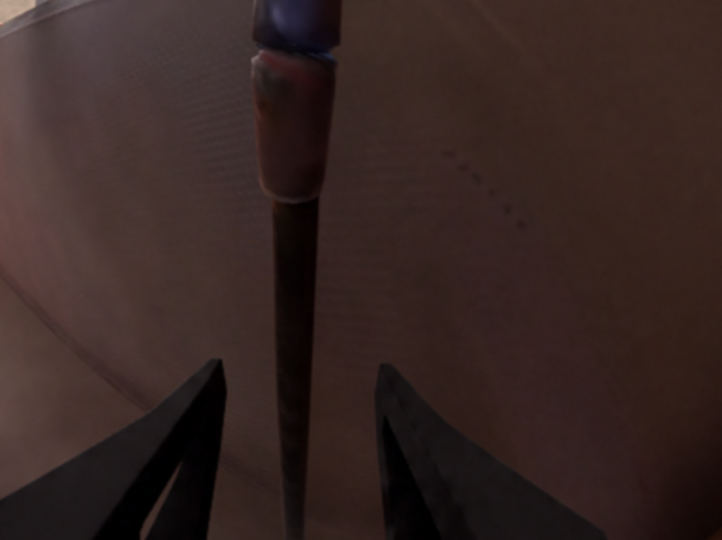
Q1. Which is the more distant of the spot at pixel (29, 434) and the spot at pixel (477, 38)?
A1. spot at pixel (29, 434)

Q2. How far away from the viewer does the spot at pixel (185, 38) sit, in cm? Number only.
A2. 32.1

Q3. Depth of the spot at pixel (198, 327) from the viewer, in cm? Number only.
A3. 50.1

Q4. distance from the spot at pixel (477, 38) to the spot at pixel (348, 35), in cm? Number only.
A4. 9.9

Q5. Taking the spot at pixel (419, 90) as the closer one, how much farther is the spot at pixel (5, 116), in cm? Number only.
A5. 29.6

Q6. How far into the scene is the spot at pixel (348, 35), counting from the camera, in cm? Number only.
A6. 26.6

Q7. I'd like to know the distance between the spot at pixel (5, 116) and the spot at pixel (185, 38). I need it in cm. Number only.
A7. 64.8

